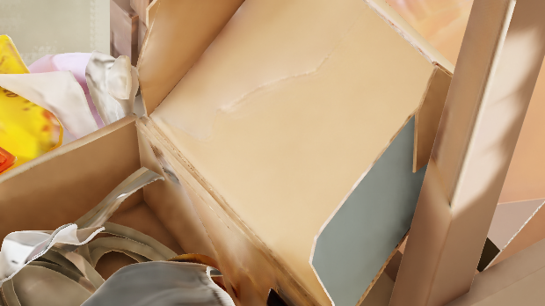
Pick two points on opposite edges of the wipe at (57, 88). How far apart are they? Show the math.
True size ≈ 3.8 cm
Edge pixels: (44, 108), (70, 70)
Apparent size = √((70 - 44)² + (108 - 70)²) = 46 px
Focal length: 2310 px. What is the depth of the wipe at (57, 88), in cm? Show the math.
Distance from the camera = focal length × true size / apparent size = 2310 × 3.8 / 46 = 190.8 cm
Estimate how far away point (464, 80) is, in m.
1.520
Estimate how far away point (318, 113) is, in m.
1.736
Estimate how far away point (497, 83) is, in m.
1.501
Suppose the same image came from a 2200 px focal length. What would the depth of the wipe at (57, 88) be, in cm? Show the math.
Distance from the camera = focal length × true size / apparent size = 2200 × 3.8 / 46 = 181.7 cm
